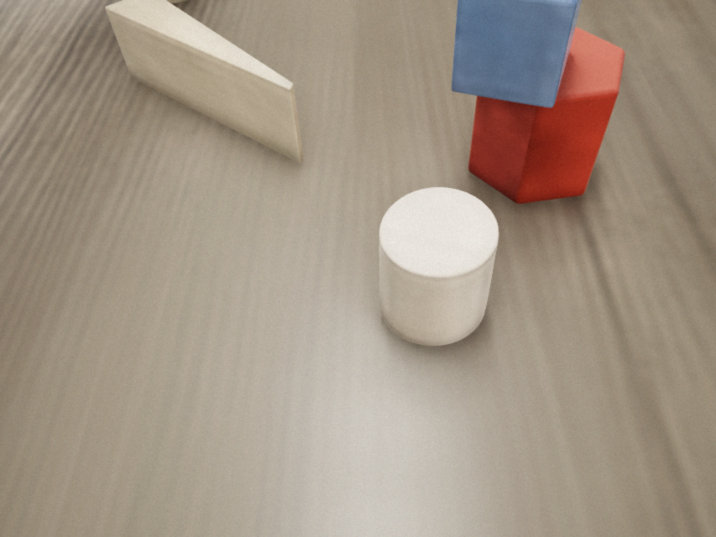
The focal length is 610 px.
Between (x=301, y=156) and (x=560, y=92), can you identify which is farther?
(x=301, y=156)

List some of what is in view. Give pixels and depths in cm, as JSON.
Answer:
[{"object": "wooden cylinder", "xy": [439, 289], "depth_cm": 14.0}, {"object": "wooden triangular wedge", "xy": [211, 79], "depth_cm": 21.1}]

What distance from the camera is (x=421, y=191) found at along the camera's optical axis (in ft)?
0.51

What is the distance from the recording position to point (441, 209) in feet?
0.49

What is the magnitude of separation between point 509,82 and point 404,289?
2.42 inches

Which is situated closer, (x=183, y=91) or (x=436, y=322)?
(x=436, y=322)

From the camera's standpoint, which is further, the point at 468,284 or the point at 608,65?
the point at 608,65

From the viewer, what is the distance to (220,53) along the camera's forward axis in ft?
0.66

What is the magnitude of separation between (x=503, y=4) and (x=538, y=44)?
0.52 inches

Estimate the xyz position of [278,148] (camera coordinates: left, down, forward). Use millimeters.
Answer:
(28, -42, 212)

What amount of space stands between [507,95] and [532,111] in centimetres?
1.0

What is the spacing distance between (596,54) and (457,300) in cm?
8.8

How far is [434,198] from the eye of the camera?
0.15 metres

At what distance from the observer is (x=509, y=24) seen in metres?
0.14

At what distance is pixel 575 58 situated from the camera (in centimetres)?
17.3

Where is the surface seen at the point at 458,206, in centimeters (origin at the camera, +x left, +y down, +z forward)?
(-2.5, -1.5, 15.0)

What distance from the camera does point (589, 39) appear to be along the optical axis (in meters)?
0.18

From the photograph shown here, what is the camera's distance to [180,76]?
22.3 centimetres
